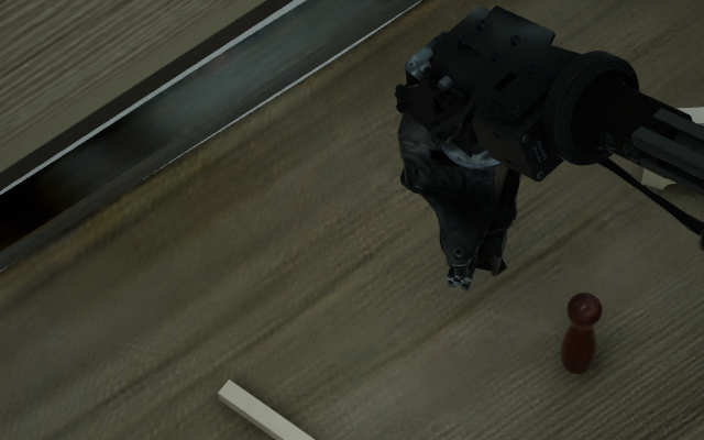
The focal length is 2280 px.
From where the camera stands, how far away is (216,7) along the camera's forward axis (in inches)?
46.18

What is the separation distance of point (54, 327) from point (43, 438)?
65mm

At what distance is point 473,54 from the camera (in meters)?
1.005

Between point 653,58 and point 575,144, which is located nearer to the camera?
point 575,144

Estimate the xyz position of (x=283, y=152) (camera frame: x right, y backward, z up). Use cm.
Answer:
(-3.9, -128.5, 3.8)

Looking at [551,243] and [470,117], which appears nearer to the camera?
[470,117]

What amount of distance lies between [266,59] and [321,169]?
0.079m

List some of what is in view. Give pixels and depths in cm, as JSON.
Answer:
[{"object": "slim red wooden pin", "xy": [580, 360], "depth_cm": 120.0}, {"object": "light wooden square stick", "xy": [272, 421], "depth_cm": 120.0}]

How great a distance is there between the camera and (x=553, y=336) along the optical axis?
1.229m

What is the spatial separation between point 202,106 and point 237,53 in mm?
39

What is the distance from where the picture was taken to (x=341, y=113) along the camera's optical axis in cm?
129.6

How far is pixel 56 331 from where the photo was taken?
4.063 feet

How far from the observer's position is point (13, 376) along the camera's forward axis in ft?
4.025

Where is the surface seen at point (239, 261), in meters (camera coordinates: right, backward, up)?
(-0.062, -1.255, -0.023)

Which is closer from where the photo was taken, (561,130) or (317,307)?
(561,130)

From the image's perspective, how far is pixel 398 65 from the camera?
130.9 centimetres

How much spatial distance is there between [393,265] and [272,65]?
0.478 ft

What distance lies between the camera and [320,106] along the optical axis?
51.11 inches
